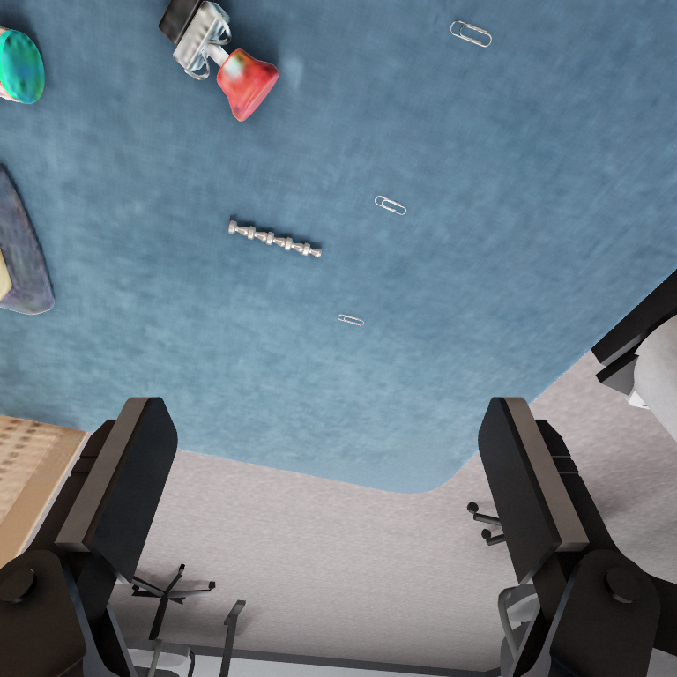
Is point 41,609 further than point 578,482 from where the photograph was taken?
No

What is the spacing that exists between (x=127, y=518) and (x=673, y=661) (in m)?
0.10

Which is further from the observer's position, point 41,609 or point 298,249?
point 298,249

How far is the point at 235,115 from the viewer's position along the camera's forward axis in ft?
0.85

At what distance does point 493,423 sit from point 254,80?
239mm

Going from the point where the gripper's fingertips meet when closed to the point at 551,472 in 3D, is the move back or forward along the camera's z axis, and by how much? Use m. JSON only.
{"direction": "back", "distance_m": 0.029}

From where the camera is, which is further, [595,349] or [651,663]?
[595,349]

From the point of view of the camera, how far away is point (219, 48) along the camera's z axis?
0.804ft

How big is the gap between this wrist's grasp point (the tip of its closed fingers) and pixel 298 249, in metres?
0.25

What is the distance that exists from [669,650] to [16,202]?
42.8 centimetres

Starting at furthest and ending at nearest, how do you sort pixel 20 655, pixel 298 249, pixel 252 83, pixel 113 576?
1. pixel 298 249
2. pixel 252 83
3. pixel 113 576
4. pixel 20 655

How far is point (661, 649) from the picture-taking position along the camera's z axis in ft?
0.22

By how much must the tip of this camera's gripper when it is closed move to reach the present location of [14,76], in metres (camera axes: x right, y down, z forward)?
(-0.192, -0.175, 0.130)

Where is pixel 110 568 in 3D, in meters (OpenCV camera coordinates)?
(-0.047, 0.047, 0.083)

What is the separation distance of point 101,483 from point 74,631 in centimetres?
2.7

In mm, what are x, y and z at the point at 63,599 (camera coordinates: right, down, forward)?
(-45, 43, 67)

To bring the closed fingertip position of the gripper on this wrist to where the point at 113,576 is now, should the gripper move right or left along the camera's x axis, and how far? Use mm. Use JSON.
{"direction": "left", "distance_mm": 44}

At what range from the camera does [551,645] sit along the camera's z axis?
0.203 feet

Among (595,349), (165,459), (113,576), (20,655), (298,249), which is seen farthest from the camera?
(595,349)

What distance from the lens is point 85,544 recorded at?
2.95 inches

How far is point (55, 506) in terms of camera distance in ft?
0.28

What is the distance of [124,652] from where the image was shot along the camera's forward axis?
3.08 inches

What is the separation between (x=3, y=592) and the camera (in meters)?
0.07

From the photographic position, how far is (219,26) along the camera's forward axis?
0.24 m

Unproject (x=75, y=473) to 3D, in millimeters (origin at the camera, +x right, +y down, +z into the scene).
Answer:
(-58, 30, 90)

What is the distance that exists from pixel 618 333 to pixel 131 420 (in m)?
0.50
